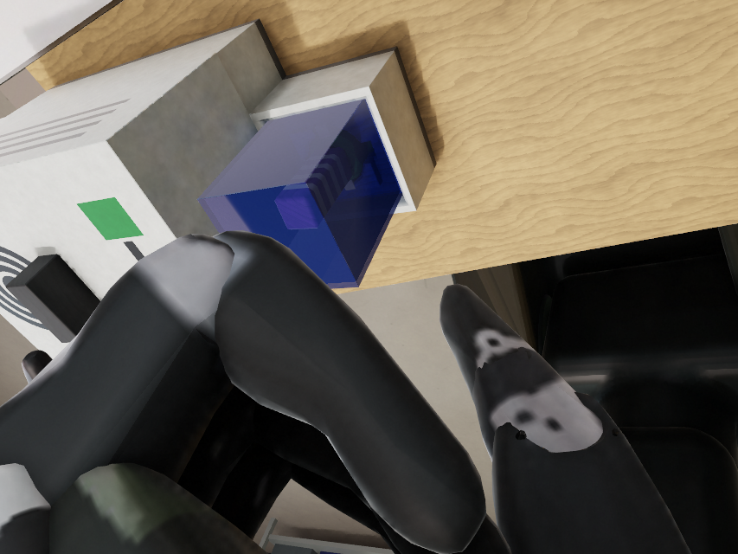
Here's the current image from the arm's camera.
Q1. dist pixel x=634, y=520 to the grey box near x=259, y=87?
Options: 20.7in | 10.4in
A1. 10.4in

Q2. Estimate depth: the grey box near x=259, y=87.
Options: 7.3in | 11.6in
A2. 11.6in

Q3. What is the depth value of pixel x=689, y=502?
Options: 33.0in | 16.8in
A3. 16.8in

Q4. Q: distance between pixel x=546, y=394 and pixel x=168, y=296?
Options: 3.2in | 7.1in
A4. 3.2in

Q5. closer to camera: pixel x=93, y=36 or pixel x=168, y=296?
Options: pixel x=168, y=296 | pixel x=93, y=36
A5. pixel x=168, y=296

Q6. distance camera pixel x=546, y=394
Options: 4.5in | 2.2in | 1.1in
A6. 4.5in

